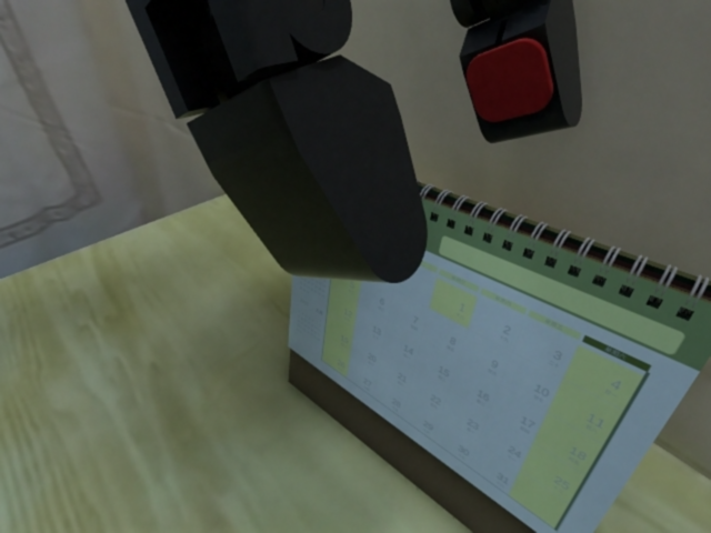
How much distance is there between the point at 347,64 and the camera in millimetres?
90

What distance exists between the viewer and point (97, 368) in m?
0.323

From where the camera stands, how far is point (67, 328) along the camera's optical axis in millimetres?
358

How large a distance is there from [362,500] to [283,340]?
0.138 metres

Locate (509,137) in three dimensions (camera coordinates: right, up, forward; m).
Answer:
(0.073, 0.061, 0.198)

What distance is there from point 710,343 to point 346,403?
7.46 inches

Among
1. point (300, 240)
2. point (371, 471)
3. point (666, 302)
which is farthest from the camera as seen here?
point (371, 471)

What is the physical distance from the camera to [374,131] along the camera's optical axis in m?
0.097

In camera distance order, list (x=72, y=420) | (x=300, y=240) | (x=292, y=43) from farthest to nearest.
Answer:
1. (x=72, y=420)
2. (x=300, y=240)
3. (x=292, y=43)

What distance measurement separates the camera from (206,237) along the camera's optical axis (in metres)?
0.460

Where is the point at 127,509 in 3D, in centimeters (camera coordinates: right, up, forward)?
(-13.2, -14.0, 24.1)

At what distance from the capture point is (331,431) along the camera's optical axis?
10.78 inches

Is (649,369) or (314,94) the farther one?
(649,369)

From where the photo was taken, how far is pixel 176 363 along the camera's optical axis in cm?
32.3

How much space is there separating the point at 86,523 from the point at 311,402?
0.143 meters

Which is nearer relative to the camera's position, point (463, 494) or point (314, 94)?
point (314, 94)

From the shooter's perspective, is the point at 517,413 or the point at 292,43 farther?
the point at 517,413

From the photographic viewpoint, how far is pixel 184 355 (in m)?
0.329

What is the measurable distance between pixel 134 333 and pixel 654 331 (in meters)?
0.355

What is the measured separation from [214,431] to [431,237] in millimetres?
199

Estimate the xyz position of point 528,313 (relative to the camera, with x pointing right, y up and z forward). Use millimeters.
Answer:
(68, -19, 166)

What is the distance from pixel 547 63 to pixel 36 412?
37.4 cm

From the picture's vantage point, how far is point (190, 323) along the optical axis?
0.357 m
